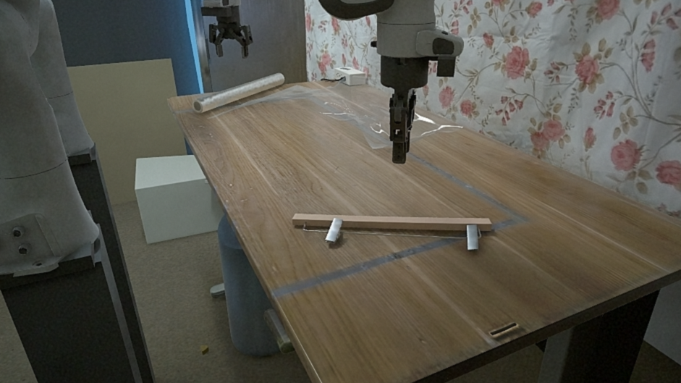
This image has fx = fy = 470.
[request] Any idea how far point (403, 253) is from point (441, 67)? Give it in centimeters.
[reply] The distance of point (403, 253) from point (441, 67) is about 29.9 cm.
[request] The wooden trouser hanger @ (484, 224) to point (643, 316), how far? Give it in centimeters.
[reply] From the wooden trouser hanger @ (484, 224) to point (643, 316) it is 52.0 cm.
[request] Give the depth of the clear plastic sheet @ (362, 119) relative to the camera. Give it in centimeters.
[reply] The distance from the camera to the clear plastic sheet @ (362, 119) is 126.3 cm.
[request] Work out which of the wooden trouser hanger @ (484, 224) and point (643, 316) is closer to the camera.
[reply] Weighing the wooden trouser hanger @ (484, 224) against point (643, 316) for camera distance, the nearer is the wooden trouser hanger @ (484, 224).
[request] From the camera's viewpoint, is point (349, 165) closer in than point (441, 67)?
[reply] no
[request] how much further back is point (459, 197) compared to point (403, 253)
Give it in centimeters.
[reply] Measured from the camera, point (459, 197) sits behind point (403, 253) by 18.2 cm.
